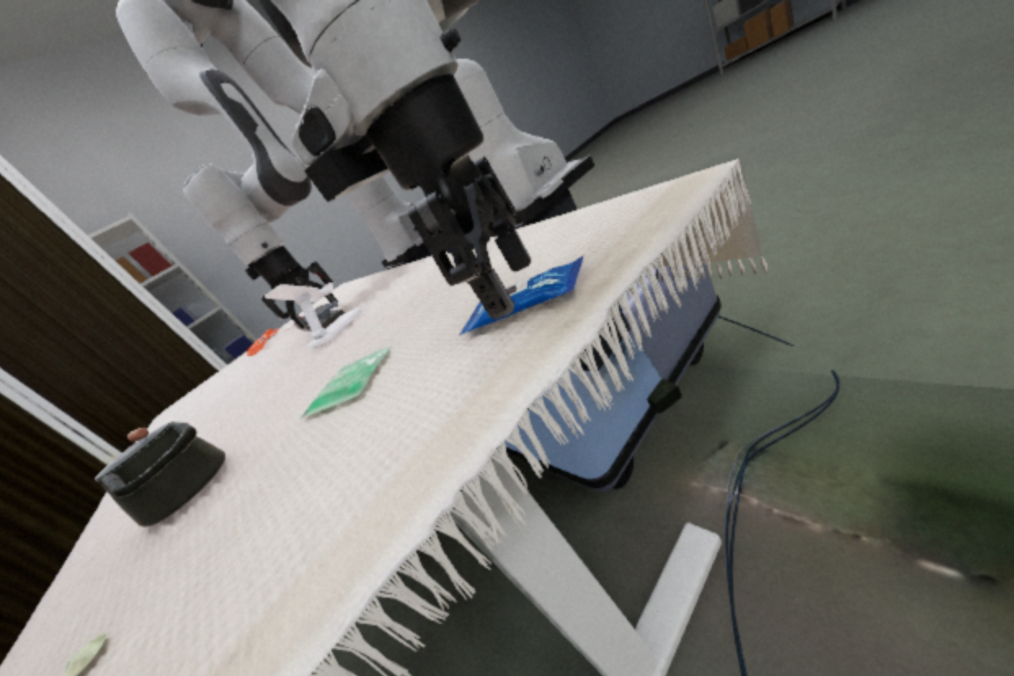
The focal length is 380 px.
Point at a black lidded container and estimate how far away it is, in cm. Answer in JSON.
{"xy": [137, 480], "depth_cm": 33.1}
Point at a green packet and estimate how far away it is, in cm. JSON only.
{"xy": [353, 374], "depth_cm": 41.7}
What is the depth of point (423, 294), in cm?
58.9
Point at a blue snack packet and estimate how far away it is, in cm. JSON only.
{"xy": [531, 297], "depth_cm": 31.6}
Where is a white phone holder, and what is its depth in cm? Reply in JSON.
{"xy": [325, 335], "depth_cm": 68.3}
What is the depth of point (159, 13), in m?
0.681
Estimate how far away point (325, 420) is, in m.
0.373
